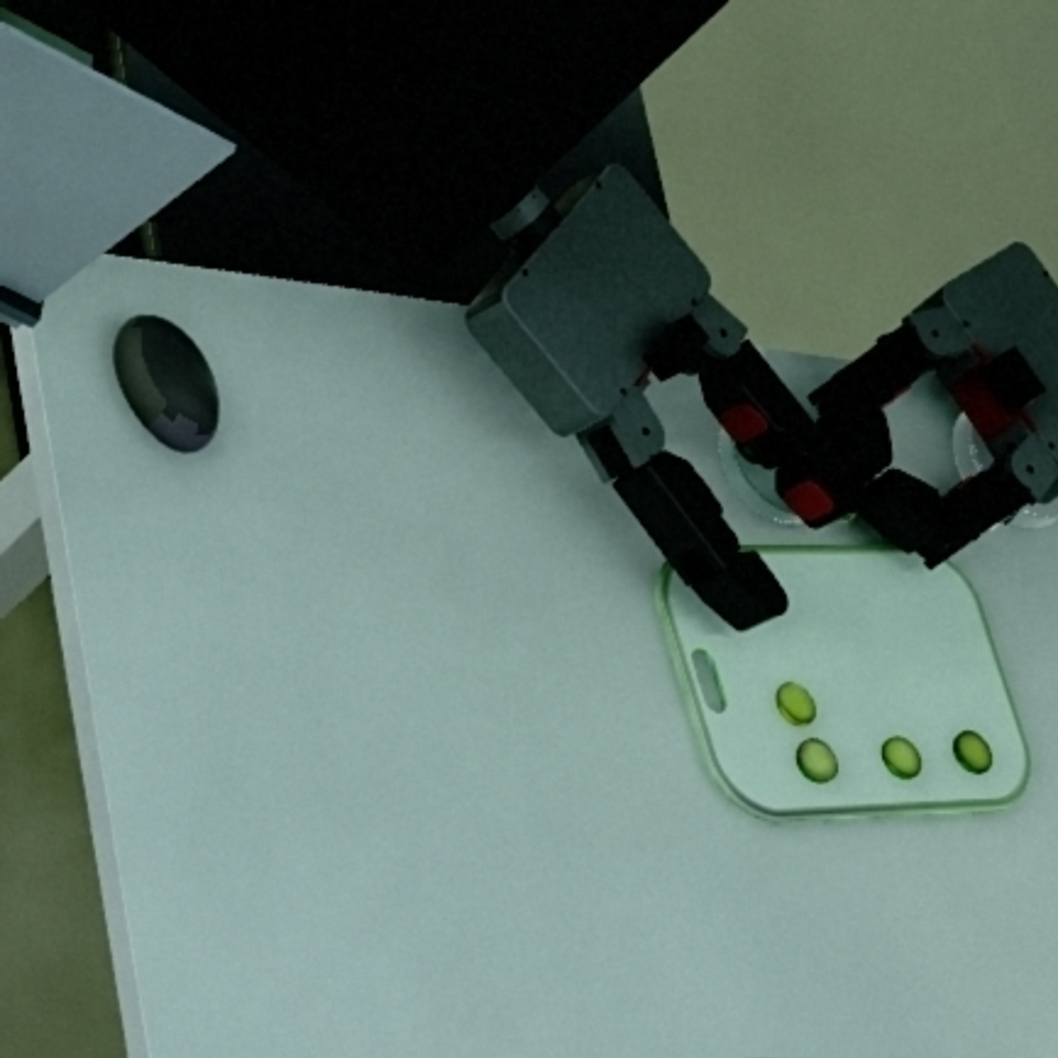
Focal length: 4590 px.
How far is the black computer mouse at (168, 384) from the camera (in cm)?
300.8
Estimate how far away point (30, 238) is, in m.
2.673
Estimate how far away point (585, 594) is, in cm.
314.1
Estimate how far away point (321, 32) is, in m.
2.460
